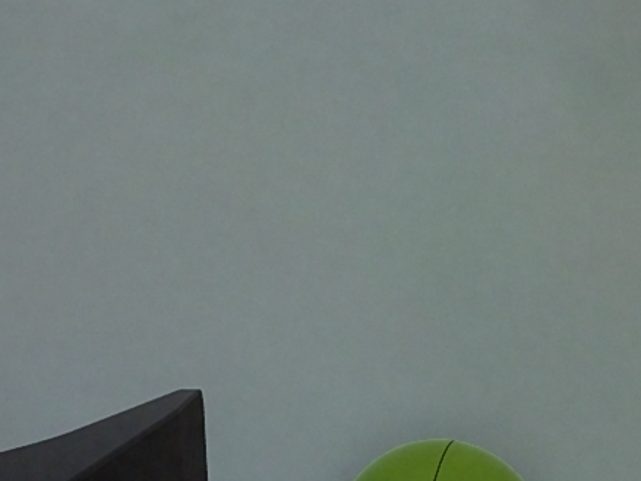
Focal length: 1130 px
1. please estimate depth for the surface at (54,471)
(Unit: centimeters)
around 7.6 cm
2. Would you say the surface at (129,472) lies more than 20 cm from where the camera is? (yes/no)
no
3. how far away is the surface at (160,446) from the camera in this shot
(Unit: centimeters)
around 9.8 cm
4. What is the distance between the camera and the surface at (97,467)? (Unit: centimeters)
around 7.9 cm
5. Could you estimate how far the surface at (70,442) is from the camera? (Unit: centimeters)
around 8.8 cm
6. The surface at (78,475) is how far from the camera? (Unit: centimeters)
around 7.5 cm
